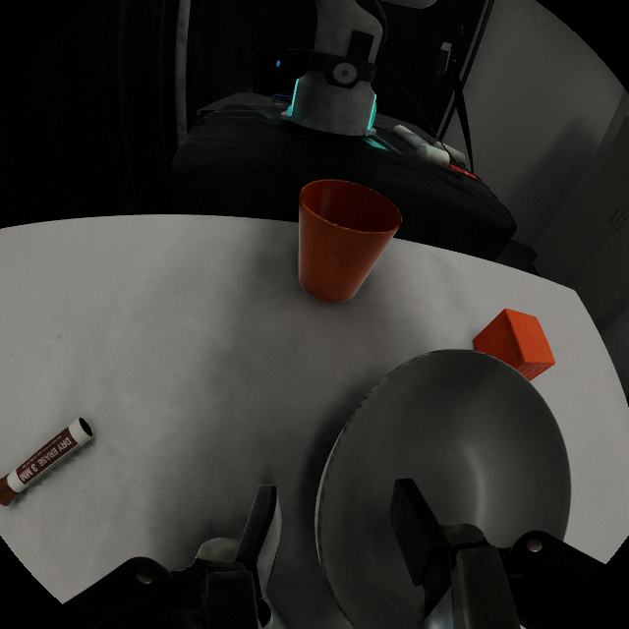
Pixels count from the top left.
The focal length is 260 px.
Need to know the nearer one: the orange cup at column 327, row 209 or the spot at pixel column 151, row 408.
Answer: The spot at pixel column 151, row 408.
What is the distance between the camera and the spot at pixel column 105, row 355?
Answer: Approx. 16.0 cm.
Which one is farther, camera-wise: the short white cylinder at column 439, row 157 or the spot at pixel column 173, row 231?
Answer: The short white cylinder at column 439, row 157.
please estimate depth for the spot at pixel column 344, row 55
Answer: Approx. 27.0 cm.
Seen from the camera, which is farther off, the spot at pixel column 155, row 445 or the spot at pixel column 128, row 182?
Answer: The spot at pixel column 128, row 182.
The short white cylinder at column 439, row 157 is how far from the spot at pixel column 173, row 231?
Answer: Approx. 45.6 cm.
